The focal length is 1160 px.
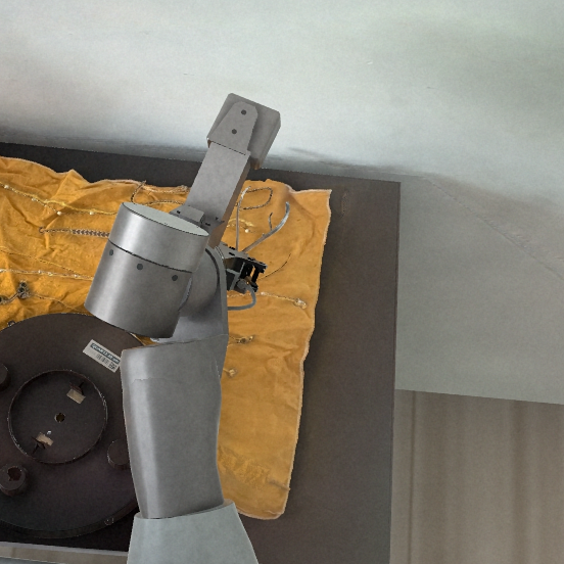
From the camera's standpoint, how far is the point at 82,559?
1711 millimetres

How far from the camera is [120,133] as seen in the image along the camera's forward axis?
118.7 centimetres

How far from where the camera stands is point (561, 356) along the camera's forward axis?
1.66 m

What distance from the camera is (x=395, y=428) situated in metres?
1.82

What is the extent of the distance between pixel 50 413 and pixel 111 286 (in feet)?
0.97

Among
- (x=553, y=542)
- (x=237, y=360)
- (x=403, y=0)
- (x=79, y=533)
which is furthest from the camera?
(x=553, y=542)

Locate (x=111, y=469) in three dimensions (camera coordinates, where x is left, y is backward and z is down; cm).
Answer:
(15.1, -103.9, 16.6)

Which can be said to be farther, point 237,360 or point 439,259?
point 439,259

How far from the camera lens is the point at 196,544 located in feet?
2.54

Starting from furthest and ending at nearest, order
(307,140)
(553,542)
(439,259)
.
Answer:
(553,542) → (439,259) → (307,140)

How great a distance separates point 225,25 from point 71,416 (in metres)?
0.38

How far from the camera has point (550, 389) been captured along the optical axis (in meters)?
1.79

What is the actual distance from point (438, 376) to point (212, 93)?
0.80m

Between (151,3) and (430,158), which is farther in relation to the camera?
(430,158)

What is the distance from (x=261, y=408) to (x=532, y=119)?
1.237ft

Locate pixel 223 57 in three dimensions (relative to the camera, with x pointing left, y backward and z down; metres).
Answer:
(0.053, -1.052, -0.204)

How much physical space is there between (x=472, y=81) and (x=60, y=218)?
420 millimetres

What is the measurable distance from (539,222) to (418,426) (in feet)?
1.99

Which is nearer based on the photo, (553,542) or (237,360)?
(237,360)

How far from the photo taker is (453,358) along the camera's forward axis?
169.9 cm

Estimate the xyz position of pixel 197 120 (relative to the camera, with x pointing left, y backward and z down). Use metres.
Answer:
(0.084, -1.153, -0.161)

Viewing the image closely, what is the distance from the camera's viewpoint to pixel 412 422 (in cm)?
182.2

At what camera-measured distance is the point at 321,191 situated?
1164 mm
